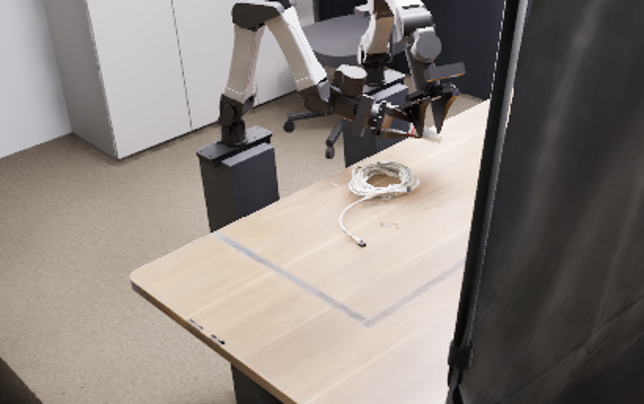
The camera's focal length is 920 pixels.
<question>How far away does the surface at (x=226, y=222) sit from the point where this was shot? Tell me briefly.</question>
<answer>About 2.41 m.</answer>
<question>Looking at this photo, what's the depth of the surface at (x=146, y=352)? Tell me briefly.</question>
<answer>The camera is 3.07 m from the surface at (x=146, y=352).</answer>
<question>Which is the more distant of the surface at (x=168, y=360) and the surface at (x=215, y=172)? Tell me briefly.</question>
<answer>I'd go with the surface at (x=168, y=360).</answer>
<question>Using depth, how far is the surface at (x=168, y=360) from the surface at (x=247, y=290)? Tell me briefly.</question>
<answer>Roughly 1.31 m in a straight line.</answer>
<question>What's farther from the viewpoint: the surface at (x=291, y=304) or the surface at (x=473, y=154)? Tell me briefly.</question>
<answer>Probably the surface at (x=473, y=154).</answer>
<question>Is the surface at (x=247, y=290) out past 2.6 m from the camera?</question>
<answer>no</answer>
